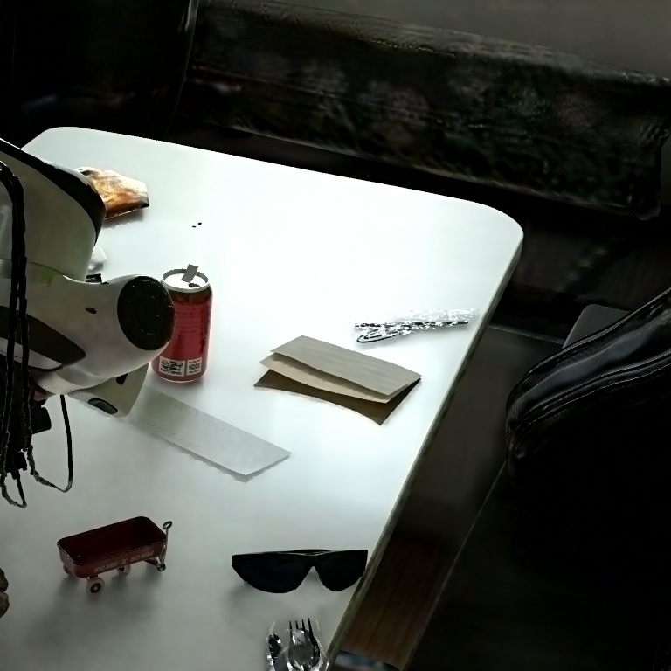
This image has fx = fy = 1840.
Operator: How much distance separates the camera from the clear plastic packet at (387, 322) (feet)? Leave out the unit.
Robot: 7.6
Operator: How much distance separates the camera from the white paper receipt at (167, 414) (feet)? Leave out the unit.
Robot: 6.8
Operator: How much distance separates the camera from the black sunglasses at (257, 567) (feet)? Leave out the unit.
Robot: 5.8
